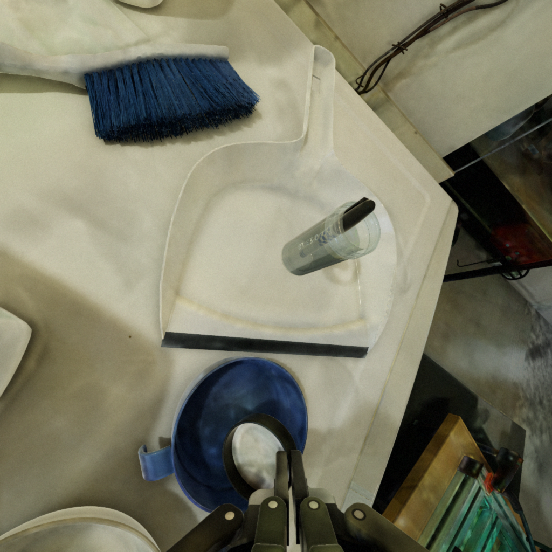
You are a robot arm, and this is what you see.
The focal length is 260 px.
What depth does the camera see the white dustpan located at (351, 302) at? Its depth is about 0.318 meters.
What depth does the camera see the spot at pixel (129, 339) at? Its depth is about 0.219 meters.
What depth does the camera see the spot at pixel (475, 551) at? Its depth is about 0.507 meters.
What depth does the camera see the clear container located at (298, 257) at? Its depth is about 0.256 meters.
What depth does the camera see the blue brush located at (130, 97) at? Its depth is about 0.227 meters.
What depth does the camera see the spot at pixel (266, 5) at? Its depth is about 0.348 meters.
